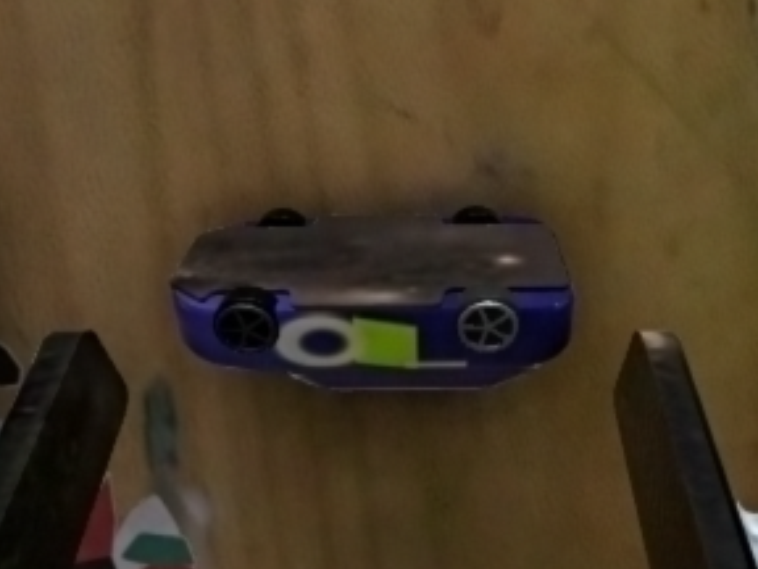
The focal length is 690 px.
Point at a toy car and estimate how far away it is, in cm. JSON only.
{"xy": [319, 288], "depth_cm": 11.3}
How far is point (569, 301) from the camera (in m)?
0.11
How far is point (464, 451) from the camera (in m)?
0.15
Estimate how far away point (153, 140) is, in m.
0.14
